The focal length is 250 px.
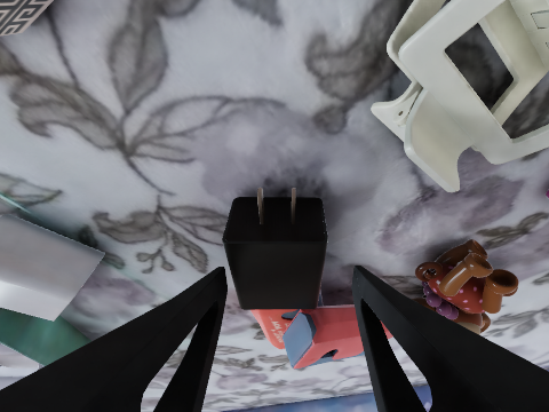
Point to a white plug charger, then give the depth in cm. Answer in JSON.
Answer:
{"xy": [30, 266], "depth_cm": 12.0}

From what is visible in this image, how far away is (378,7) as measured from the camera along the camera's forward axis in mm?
68

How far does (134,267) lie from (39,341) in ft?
0.293

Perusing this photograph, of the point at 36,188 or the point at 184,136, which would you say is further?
the point at 36,188

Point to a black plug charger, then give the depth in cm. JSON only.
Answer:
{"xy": [270, 228], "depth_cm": 9.9}

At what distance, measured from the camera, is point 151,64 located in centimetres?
8.4

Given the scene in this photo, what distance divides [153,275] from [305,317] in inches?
3.91

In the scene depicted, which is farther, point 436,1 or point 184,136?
point 184,136

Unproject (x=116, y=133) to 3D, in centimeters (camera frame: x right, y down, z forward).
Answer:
(-5.9, -2.8, 10.1)

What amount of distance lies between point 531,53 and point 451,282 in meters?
0.101

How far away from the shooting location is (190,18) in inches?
2.95

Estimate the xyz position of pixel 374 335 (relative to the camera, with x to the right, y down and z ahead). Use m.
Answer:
(0.039, 0.050, 0.091)

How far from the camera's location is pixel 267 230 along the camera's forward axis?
0.098 m

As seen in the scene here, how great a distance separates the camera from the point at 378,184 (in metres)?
0.108

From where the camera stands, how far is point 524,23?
2.49 inches

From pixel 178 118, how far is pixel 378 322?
110mm

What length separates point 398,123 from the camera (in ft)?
0.224

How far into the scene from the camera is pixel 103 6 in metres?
0.075
